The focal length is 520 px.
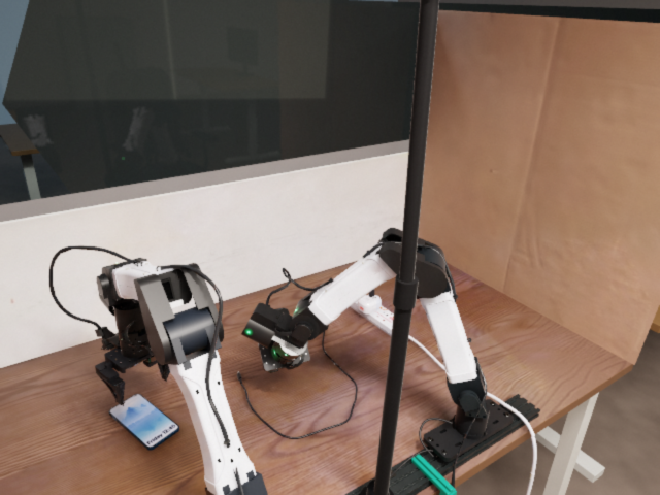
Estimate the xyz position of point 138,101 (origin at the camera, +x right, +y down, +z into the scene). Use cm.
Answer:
(-45.5, -34.7, 123.5)

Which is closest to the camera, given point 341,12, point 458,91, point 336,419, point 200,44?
point 336,419

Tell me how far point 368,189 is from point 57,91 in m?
0.936

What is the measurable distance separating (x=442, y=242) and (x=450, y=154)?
1.016ft

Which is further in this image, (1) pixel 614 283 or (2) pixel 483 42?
(2) pixel 483 42

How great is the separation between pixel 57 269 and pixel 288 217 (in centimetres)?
63.3

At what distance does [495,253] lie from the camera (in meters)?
1.616

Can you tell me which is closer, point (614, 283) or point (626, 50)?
point (626, 50)

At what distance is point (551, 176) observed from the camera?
55.05 inches

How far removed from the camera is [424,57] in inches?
22.16

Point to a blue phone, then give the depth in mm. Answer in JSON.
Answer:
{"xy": [160, 425], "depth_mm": 1078}

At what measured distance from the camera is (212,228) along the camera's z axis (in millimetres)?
1428

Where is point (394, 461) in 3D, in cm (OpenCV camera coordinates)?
(12.7, 42.3, 102.6)

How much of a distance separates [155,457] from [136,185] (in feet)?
2.149

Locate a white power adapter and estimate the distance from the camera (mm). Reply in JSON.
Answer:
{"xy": [373, 302], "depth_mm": 1445}

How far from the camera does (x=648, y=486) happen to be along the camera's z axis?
6.275 feet

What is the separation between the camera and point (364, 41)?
1540 millimetres

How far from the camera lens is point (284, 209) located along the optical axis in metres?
1.542

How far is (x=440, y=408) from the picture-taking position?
1.161 m
